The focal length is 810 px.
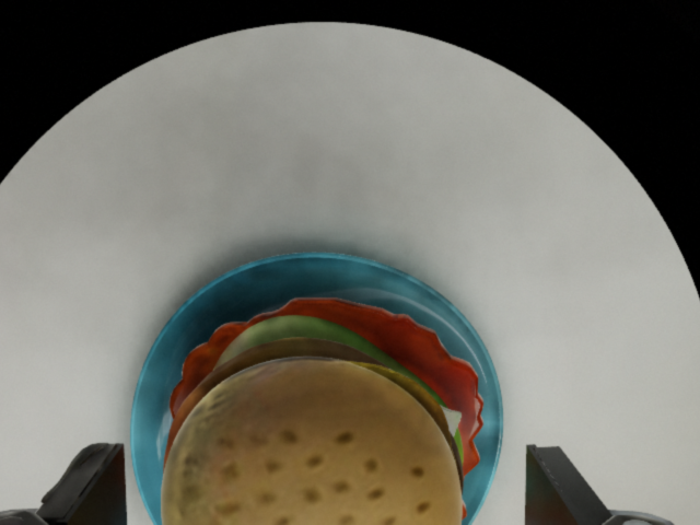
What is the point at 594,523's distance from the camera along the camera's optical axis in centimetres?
13.7

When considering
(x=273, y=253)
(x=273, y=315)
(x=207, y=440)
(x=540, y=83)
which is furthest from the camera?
(x=273, y=253)

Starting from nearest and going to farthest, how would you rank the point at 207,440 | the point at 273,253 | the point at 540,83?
the point at 540,83
the point at 207,440
the point at 273,253

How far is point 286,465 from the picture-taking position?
0.160 metres

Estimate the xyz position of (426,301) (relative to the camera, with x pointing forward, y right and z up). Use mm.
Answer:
(219, 20, -10)

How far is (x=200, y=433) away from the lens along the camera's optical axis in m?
0.167

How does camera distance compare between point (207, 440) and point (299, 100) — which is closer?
point (207, 440)

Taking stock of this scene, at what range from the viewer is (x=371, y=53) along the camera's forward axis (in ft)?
0.699

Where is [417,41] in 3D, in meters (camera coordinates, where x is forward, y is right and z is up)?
(0.213, 0.018, 0.058)

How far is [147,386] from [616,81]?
210 millimetres

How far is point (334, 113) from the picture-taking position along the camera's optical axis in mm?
215

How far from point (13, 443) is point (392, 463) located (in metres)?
0.122

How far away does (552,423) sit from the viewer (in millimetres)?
228

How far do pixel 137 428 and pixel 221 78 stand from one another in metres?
0.095

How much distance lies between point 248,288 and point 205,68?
59mm

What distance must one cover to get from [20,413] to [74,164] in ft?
0.234

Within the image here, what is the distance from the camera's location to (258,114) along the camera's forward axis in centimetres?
21.5

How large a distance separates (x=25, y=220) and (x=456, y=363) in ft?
0.395

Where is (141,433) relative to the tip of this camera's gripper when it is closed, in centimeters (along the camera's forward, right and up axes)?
(2.9, -5.0, 0.1)

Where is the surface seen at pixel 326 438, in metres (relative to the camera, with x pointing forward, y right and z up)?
(0.160, -0.005, -0.035)

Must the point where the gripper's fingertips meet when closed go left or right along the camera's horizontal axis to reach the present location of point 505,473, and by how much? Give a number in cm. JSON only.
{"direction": "right", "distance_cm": 4.9}

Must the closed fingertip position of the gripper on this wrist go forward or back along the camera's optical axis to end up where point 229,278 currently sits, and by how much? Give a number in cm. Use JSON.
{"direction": "forward", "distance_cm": 2.3}

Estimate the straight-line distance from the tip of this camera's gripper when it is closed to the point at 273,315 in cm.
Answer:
3.8

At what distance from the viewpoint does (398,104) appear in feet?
0.705

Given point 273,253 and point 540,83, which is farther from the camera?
point 273,253

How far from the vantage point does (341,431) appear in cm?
16.1

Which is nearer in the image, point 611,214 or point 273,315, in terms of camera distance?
point 273,315
